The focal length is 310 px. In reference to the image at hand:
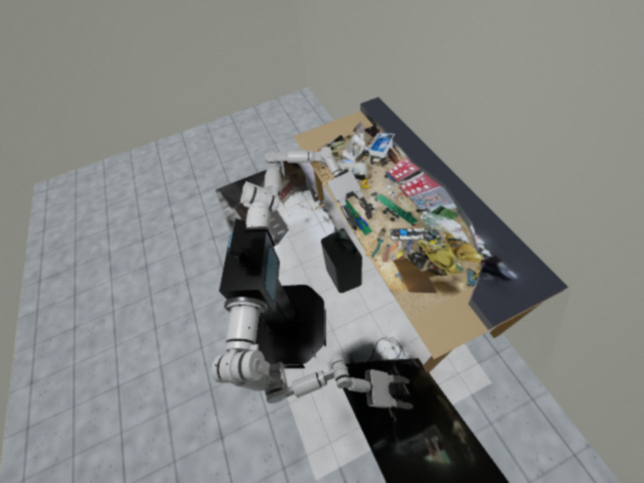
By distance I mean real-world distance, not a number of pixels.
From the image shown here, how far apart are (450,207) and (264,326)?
1343 millimetres

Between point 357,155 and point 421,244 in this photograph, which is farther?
point 357,155

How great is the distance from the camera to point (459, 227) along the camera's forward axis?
160.7 cm

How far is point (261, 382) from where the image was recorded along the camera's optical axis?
1.328 metres

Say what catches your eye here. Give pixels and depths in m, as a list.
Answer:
- green circuit board [379,198]: 1.841 m
- red circuit board [411,190]: 1.817 m
- crumpled plastic wrap [448,225]: 1.634 m

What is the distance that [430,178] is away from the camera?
1.862 metres

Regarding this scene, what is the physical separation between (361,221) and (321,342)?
0.784 m

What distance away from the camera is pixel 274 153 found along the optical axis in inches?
72.90

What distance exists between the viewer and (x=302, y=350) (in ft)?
6.265

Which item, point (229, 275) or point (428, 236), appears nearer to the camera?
point (229, 275)

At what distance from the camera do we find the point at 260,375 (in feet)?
3.771

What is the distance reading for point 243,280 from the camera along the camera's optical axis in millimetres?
1267

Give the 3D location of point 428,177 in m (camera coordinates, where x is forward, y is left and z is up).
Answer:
(1.868, -0.635, 0.382)

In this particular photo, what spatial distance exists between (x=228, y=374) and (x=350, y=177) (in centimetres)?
116.4

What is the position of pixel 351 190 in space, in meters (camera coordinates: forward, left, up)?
(1.746, -0.166, 0.284)

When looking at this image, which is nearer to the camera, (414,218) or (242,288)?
(242,288)

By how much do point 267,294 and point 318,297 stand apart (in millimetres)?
783

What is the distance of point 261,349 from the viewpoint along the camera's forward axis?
193.8 cm
